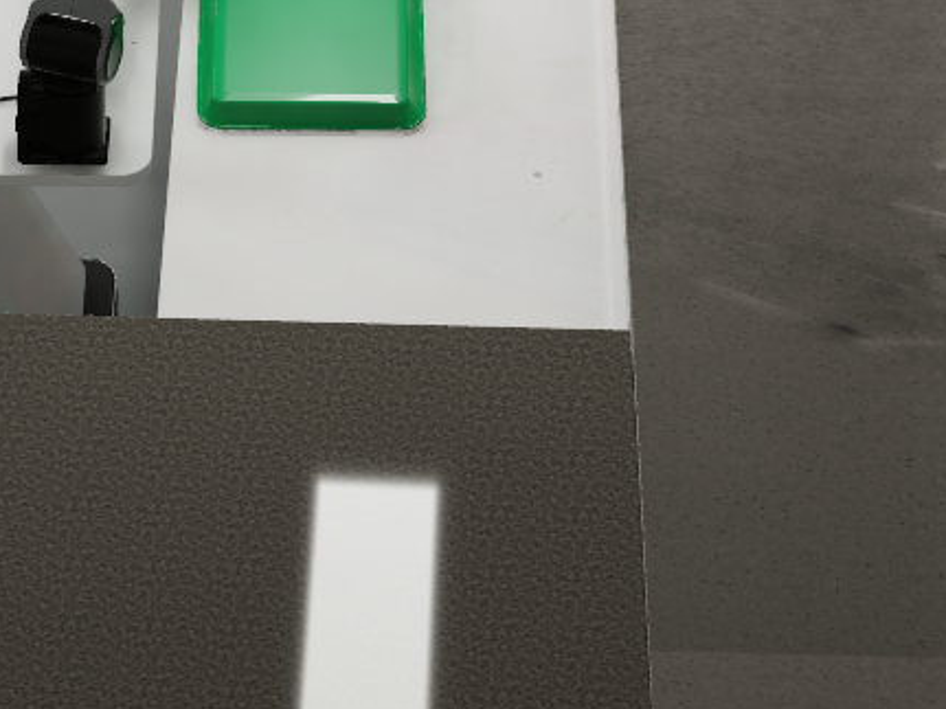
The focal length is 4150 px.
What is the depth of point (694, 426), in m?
3.90
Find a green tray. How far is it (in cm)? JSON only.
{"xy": [268, 29], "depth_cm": 447.9}
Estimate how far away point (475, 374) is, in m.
3.95
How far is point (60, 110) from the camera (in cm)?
431.2
